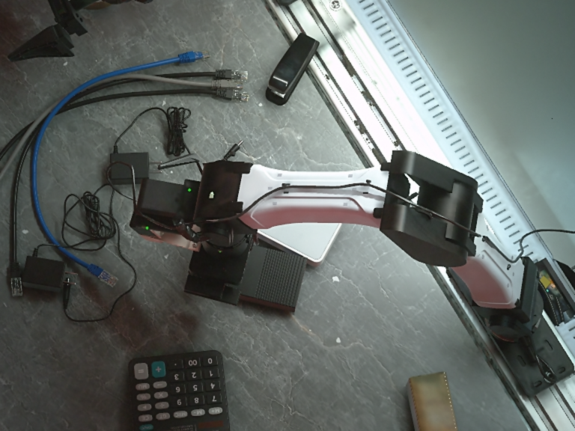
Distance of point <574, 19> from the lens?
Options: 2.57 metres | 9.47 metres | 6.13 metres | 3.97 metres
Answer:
2.57 metres
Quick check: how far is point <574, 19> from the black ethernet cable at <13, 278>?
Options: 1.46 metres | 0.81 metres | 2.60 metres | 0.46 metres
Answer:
0.81 metres
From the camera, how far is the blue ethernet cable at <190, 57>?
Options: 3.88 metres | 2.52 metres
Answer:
2.52 metres
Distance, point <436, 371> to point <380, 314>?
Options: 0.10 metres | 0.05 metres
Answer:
0.10 metres
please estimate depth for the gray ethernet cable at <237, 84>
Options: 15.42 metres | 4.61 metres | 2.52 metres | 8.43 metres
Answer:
2.52 metres
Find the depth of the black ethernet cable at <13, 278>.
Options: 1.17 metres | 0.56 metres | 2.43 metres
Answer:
2.43 metres
